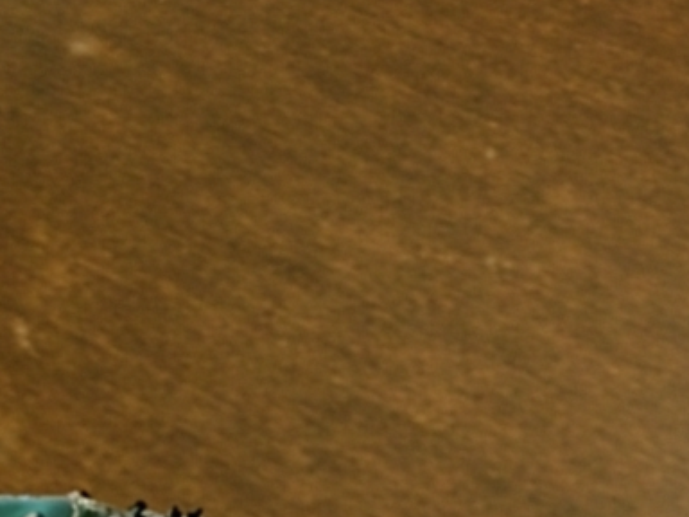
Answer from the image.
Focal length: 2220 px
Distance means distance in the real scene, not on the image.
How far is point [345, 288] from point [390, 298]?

0.3 inches

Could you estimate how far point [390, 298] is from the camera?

12.4 inches

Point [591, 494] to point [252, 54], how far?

4.1 inches

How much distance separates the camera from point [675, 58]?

13.6 inches

